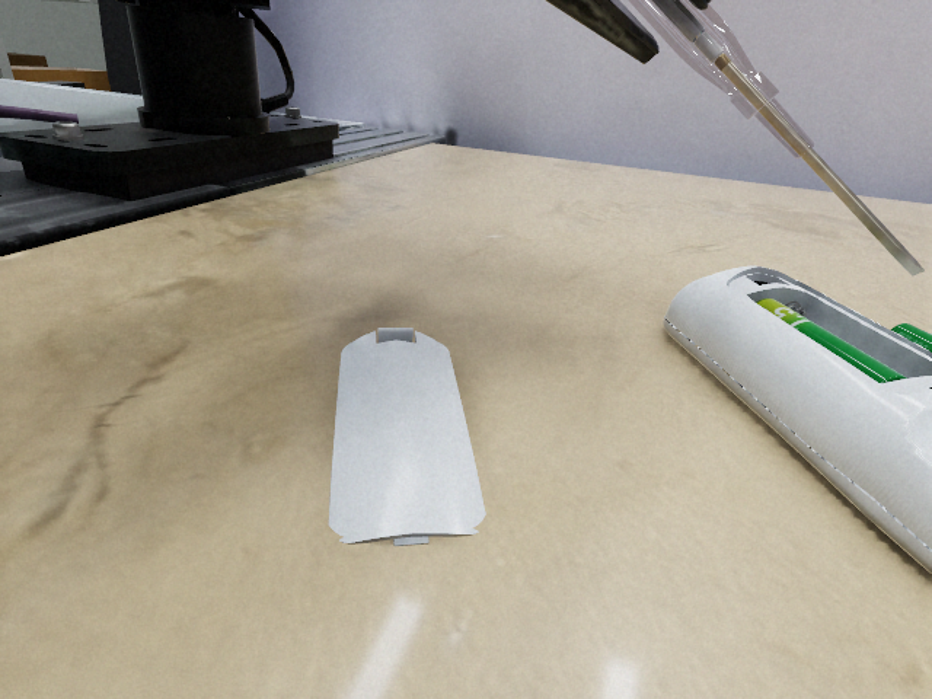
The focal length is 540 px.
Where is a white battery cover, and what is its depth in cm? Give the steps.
Pixel: (420, 428)
Edges: (333, 436), (468, 436)
Apparent size = 468 - 333 = 135 px
Real size ≈ 2.7 cm
Distance from the camera = focal length * real size / apparent size = 540 * 2.7 / 135 = 10.8 cm
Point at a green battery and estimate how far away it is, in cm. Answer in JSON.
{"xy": [849, 354], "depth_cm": 12.1}
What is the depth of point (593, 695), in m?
0.069
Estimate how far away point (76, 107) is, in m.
0.516
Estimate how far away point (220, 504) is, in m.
0.093
